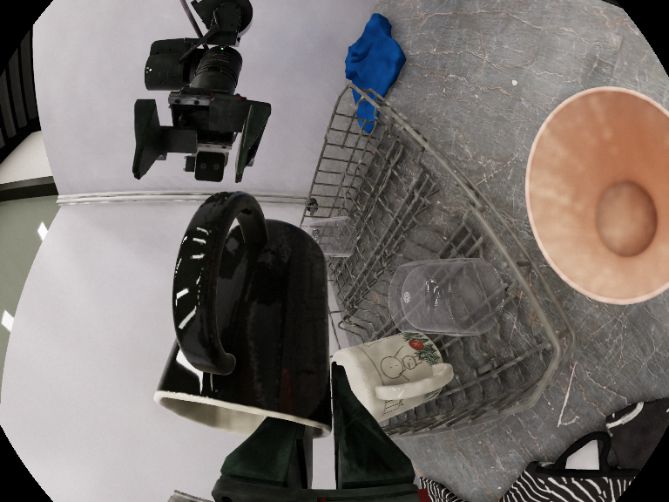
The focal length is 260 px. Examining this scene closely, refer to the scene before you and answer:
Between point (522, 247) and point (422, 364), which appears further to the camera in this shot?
point (422, 364)

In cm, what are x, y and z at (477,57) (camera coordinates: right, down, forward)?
(17.6, -23.8, 22.2)

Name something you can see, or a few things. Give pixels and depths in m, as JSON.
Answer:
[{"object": "blue cloth", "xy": [368, 66], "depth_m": 0.426}, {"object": "black mug", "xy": [233, 375], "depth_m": 0.078}, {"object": "grey wire dish rack", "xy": [532, 297], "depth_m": 0.118}, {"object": "clear cup", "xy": [419, 284], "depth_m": 0.205}]

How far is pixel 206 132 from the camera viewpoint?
0.268 metres

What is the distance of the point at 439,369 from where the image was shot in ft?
0.877

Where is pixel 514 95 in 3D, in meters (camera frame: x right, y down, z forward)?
(0.189, -0.163, 0.192)

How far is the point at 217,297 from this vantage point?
105 mm

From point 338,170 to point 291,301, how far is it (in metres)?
0.551

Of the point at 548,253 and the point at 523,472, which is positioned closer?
the point at 548,253

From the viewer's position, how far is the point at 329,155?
67.0 cm

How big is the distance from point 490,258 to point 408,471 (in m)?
0.245

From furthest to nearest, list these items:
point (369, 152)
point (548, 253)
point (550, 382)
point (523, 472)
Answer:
point (369, 152), point (523, 472), point (550, 382), point (548, 253)

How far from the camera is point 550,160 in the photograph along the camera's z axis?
94mm

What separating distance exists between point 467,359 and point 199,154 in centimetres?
42.8

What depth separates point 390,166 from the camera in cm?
38.6

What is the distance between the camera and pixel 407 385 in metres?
0.220

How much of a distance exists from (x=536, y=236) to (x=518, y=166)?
166mm

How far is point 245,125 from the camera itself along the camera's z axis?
20.6 centimetres
